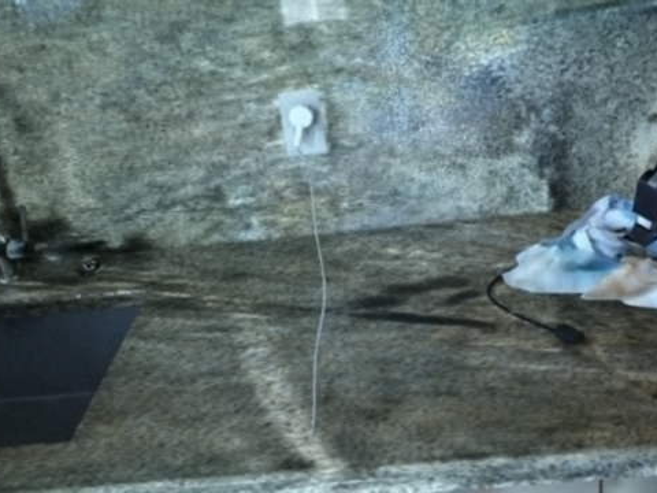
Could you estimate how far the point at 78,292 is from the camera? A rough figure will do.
about 1.3 m
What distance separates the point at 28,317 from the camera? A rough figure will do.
about 1.3 m
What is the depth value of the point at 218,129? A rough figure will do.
about 1.3 m
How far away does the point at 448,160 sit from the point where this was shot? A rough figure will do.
about 1.3 m
